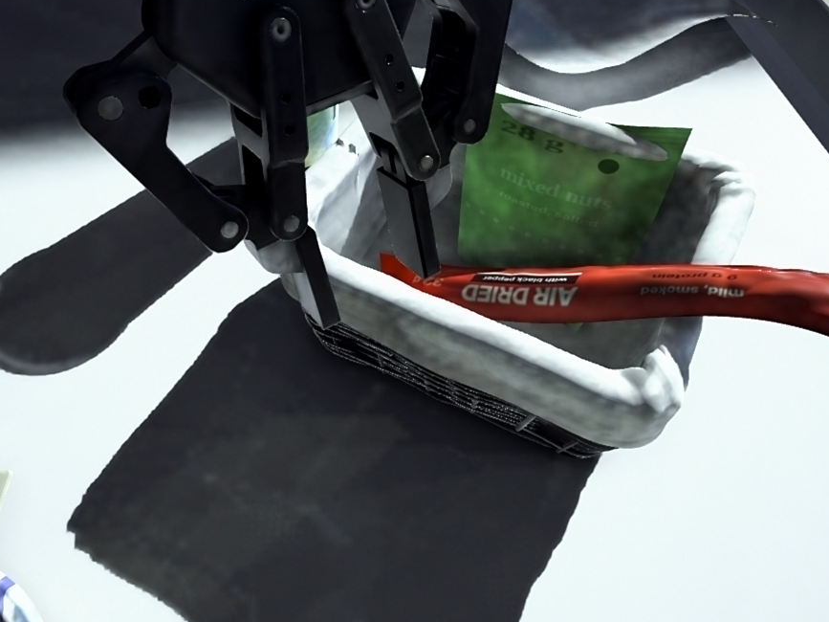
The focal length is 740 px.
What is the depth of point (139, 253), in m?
0.43
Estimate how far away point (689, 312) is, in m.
0.28
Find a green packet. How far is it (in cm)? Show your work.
Location: (551, 207)
Edges: (463, 175), (657, 211)
Apparent size = sqrt((657 - 463)^2 + (211 - 175)^2) = 197 px
True size ≈ 9.7 cm
Depth = focal length * true size / apparent size = 740 * 9.7 / 197 = 36.4 cm
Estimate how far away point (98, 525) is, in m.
0.34
